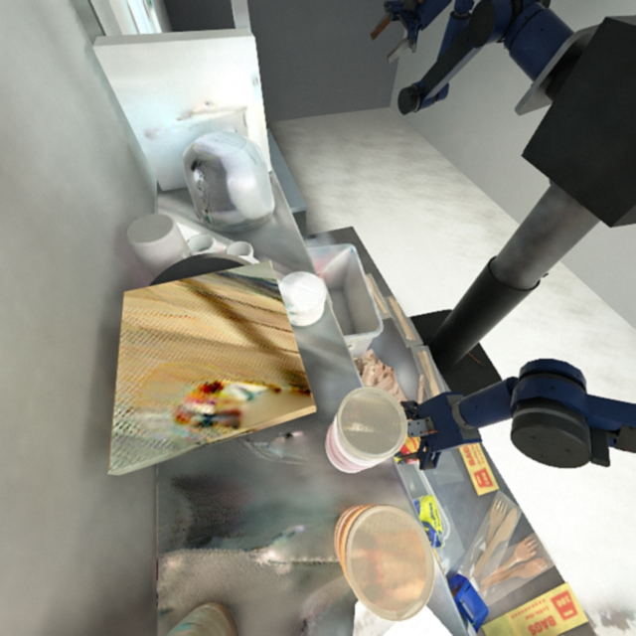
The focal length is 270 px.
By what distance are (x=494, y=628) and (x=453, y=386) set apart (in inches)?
35.12

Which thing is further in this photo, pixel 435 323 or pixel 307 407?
pixel 435 323

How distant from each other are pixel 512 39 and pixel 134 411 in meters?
1.074

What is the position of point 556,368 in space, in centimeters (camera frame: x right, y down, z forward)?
(27.1, 5.7, 31.2)

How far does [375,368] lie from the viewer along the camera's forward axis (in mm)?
748

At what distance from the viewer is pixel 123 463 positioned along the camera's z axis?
0.229m

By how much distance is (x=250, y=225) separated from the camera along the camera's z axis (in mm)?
600

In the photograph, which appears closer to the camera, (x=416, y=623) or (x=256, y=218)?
(x=416, y=623)

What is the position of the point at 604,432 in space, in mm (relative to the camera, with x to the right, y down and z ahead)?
(279, 112, 267)

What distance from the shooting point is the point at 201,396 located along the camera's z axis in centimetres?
26.0

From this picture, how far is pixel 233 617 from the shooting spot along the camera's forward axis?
274mm

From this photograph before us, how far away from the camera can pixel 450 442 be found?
0.441 m

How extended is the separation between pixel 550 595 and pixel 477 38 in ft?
4.046

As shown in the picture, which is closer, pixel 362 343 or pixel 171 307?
pixel 171 307

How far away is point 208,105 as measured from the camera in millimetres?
568

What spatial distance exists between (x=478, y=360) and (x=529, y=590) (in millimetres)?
981

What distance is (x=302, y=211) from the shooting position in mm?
1683

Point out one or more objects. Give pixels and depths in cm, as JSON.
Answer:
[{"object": "wooden cutlery", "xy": [529, 566], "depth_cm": 53.2}, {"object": "wood-patterned board", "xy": [233, 341], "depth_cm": 29.3}, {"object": "orange cup", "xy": [380, 578], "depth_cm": 17.9}]
